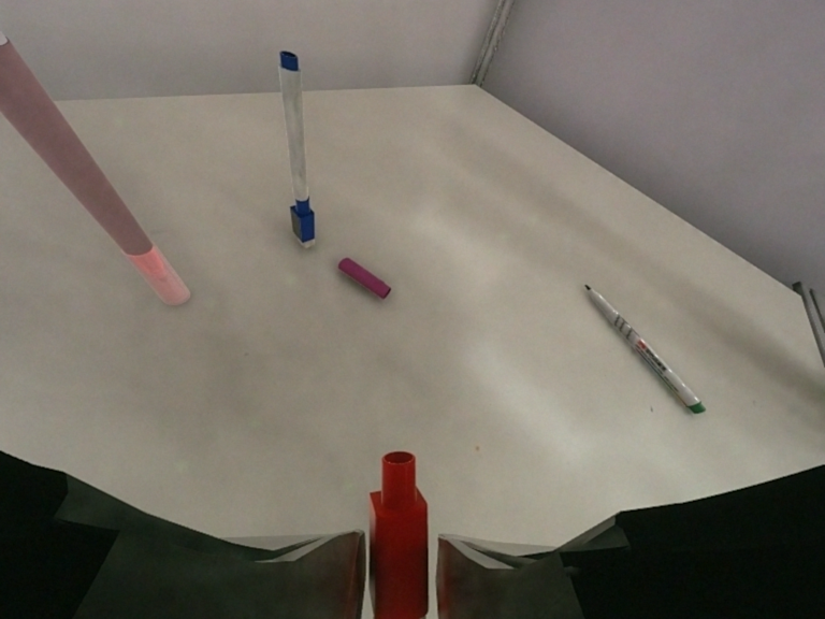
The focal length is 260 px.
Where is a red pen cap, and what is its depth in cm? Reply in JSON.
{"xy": [397, 517], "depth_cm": 6.2}
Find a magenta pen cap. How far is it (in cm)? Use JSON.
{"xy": [362, 274], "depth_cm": 19.2}
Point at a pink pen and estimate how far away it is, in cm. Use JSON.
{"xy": [67, 161], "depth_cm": 8.8}
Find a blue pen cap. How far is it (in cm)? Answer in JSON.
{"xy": [305, 213], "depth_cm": 17.9}
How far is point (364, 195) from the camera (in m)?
0.261
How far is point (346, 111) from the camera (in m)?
0.348
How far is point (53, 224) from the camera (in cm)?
16.2
